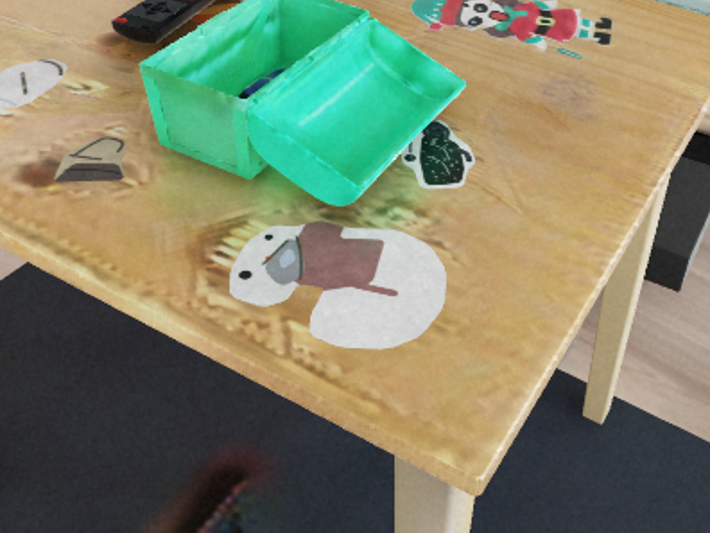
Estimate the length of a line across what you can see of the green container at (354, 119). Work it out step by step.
Physical span ≈ 16.6 cm
Opposite edges: (165, 47), (421, 132)
Apparent span = √((421 − 165)² + (132 − 47)²) = 270 px
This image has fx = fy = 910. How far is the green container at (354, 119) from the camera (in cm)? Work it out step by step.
Distance = focal length × physical span / apparent span = 910 × 16.6 / 270 = 55.9 cm
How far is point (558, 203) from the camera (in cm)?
55.3
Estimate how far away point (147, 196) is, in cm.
53.2
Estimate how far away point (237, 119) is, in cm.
52.3
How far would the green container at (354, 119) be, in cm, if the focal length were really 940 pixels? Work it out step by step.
Distance = focal length × physical span / apparent span = 940 × 16.6 / 270 = 57.8 cm
